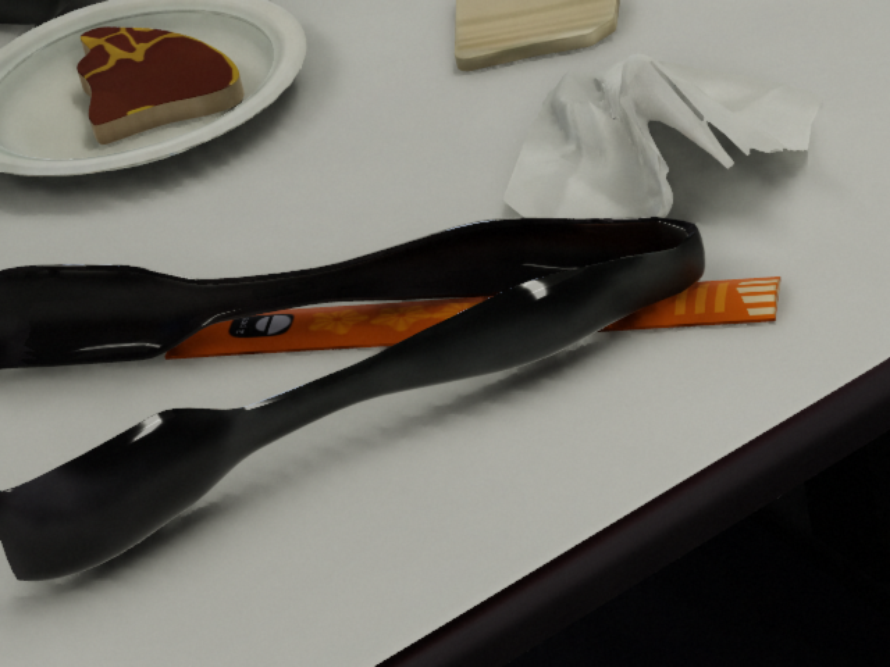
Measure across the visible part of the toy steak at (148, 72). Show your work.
True size: about 6.2 cm
Opposite edges: (83, 91), (222, 51)
Apparent size = sqrt((222 - 83)^2 + (91 - 51)^2) = 145 px
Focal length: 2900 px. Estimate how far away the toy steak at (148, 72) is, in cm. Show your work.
Depth = focal length * true size / apparent size = 2900 * 6.2 / 145 = 124.0 cm
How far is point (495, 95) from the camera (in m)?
1.173
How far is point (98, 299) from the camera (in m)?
1.059
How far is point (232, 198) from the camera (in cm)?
114.5
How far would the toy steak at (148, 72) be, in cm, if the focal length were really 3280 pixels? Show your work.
Depth = focal length * true size / apparent size = 3280 * 6.2 / 145 = 140.2 cm
